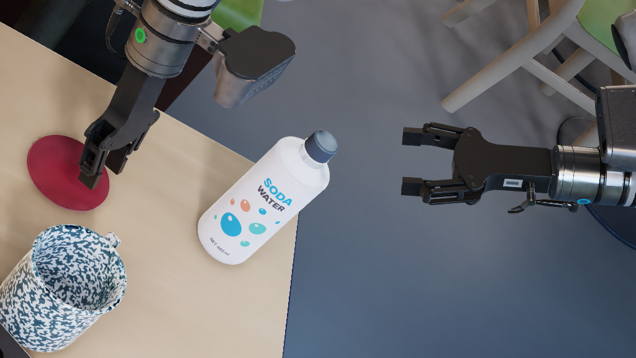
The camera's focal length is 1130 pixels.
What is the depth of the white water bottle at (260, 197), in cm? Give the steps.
Actual size ≈ 6.6 cm
Endpoints: (241, 178), (285, 223)
Apparent size = √((285 − 241)² + (223 − 178)²) = 63 px
Depth = focal length × actual size / apparent size = 1130 × 6.6 / 63 = 118.4 cm
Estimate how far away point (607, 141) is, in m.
1.037
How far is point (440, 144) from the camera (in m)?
1.172
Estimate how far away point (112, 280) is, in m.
1.016
